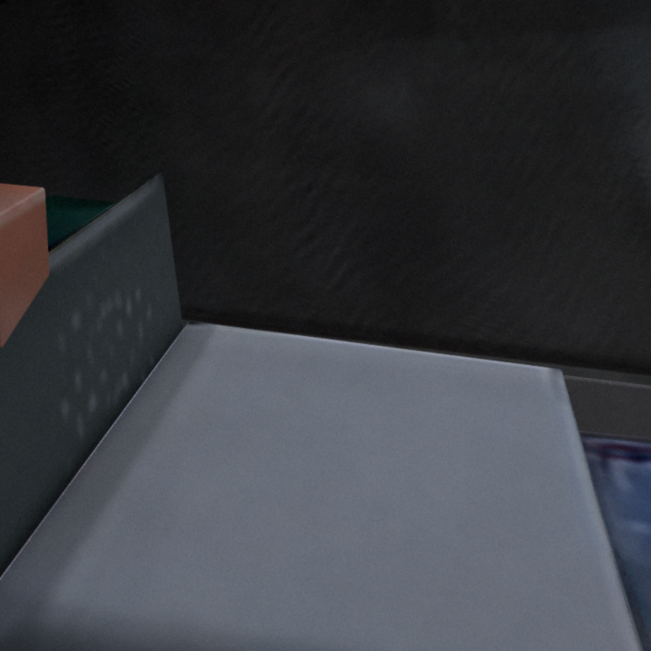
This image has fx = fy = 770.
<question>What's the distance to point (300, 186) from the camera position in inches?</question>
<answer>The z-distance from the camera to point (300, 186) is 15.4 inches.</answer>
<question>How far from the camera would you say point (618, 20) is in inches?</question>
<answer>From the lens, point (618, 20) is about 13.2 inches away.</answer>
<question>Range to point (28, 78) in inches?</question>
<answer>The distance between the lens and point (28, 78) is 15.2 inches.</answer>
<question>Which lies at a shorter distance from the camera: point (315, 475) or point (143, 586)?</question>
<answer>Weighing point (315, 475) against point (143, 586) for camera distance, the nearer is point (143, 586).</answer>
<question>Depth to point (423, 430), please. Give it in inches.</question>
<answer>The camera sees point (423, 430) at a depth of 8.2 inches.</answer>
